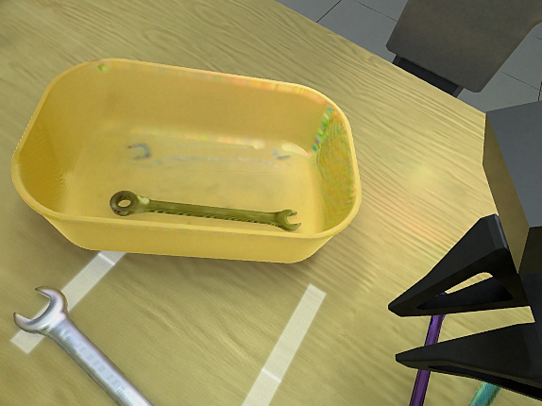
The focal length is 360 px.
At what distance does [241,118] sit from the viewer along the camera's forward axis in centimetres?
36.4

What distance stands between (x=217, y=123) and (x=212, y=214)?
0.102m

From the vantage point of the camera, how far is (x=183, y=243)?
0.867 ft

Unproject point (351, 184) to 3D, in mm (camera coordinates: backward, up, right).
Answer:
(-293, 15, 65)

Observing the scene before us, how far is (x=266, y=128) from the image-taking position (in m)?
0.375

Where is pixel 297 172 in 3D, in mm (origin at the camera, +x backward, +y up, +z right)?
(-370, 31, 27)

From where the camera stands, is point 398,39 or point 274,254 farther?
point 398,39

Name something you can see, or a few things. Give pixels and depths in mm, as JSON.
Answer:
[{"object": "yellow storage box", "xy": [172, 128], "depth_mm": 367}, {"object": "silver wrench", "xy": [94, 364], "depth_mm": 243}, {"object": "olive-yellow wrench", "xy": [273, 220], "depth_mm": 328}]

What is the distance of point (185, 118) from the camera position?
0.362 m

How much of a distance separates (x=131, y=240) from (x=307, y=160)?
19.4 centimetres

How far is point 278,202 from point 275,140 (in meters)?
0.076

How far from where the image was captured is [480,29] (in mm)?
505

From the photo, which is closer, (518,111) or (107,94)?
(518,111)

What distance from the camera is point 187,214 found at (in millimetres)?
316

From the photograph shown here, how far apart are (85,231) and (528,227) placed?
24.6 centimetres

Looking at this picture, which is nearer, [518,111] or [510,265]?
[518,111]

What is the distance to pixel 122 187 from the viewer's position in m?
0.323

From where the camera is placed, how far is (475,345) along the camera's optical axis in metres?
0.154
